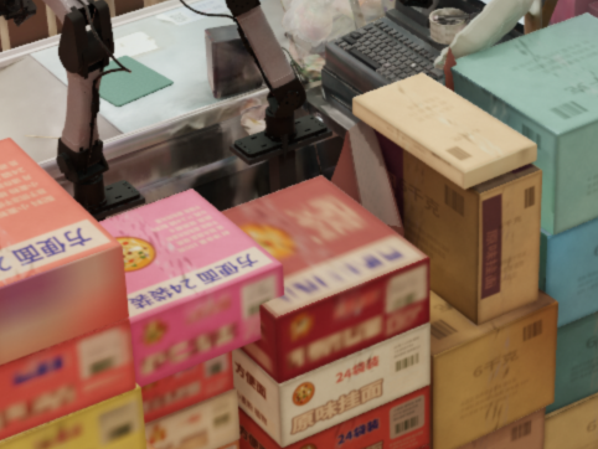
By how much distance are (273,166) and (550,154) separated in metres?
0.861

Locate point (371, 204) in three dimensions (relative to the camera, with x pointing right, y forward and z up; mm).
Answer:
(135, 3805, 38)

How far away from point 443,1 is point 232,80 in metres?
0.494

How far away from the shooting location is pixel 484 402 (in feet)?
12.517

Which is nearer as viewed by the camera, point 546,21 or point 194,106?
point 546,21

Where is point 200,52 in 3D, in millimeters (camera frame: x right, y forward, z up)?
(-227, 4709, 396)

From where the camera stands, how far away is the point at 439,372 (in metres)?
3.704

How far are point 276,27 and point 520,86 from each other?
110.8 centimetres

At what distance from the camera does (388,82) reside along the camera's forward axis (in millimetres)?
4289

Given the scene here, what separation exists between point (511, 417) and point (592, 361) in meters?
0.241

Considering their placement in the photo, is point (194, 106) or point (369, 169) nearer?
point (369, 169)

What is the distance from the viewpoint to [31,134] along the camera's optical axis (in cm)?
447.4

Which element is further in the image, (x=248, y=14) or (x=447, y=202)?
(x=248, y=14)

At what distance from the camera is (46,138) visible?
4451 mm

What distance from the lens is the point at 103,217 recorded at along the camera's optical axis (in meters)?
4.143

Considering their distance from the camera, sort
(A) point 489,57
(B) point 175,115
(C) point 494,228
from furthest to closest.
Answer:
(B) point 175,115 > (A) point 489,57 > (C) point 494,228

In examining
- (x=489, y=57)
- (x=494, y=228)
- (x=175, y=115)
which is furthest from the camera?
(x=175, y=115)

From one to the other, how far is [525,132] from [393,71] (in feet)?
2.050

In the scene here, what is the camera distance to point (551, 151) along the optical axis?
369.1 centimetres

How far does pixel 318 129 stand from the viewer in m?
4.370

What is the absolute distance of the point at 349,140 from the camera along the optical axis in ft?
12.571

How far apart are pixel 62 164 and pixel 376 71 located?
2.330ft

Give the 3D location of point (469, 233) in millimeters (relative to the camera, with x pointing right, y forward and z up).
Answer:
(305, 3668, -17)
